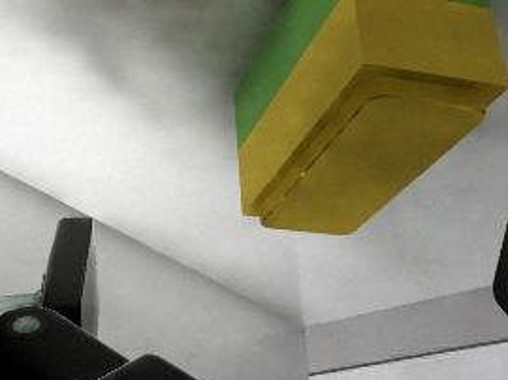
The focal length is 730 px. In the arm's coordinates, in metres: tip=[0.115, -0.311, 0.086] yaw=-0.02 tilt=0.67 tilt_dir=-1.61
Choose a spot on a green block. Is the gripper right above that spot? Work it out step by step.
Green block: at (301, 25)
Spot straight below the gripper: (281, 168)
Error right in the image: about 0.005 m
Error up in the image: about 0.017 m
Image right, in the arm's axes = (cos(yaw), sin(yaw)) = (cos(-0.02), sin(-0.02)) = (1.000, -0.020)
Image up, in the arm's axes = (-sin(yaw), cos(yaw)) = (0.020, 1.000)
Move = error right * image right + error up * image up = 0.005 * (1.000, -0.020) + 0.017 * (0.020, 1.000) = (0.005, 0.017) m
New position = tip + move = (0.115, -0.311) + (0.005, 0.017) = (0.120, -0.294) m
Distance to move = sqrt(0.005^2 + 0.017^2) = 0.018 m
Lined up (within 0.02 m)? 0.018 < 0.02, so yes
